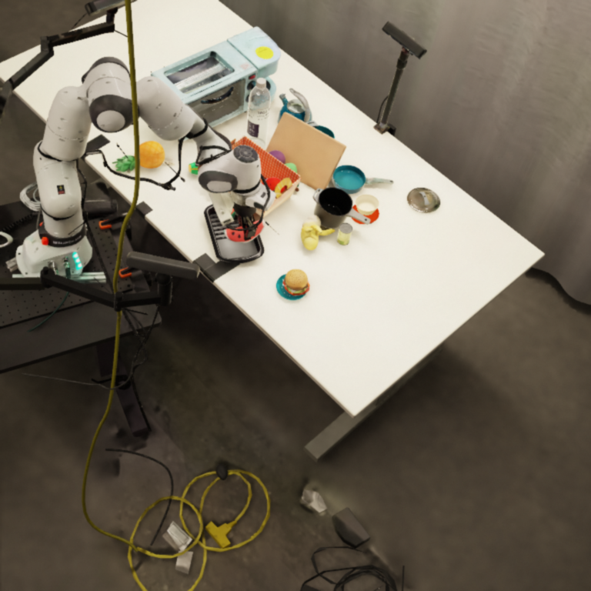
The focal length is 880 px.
Please estimate how far the point at (302, 493) lies from the black pot @ (338, 200). Give it in m. Digits only.
1.06
How far away does the toy hamburger @ (298, 278) sit from the point where this was shot (m)? Digits only.
2.64
At what distance from the camera does the black pot @ (338, 200) appear (m)? Digits only.
2.89
Who's closer to the camera, the point at (440, 110) or the cream bowl @ (363, 205)?
cream bowl @ (363, 205)
Compute the depth of the blue pan @ (349, 174) in camera coordinates. Give it in m. Digits only.
3.01
The point at (167, 35) nearer to the lens than the orange toy pineapple @ (151, 153)? (yes/no)
No.
Which is farther away in this picture, the point at (358, 343) or the point at (100, 400)?
point at (100, 400)
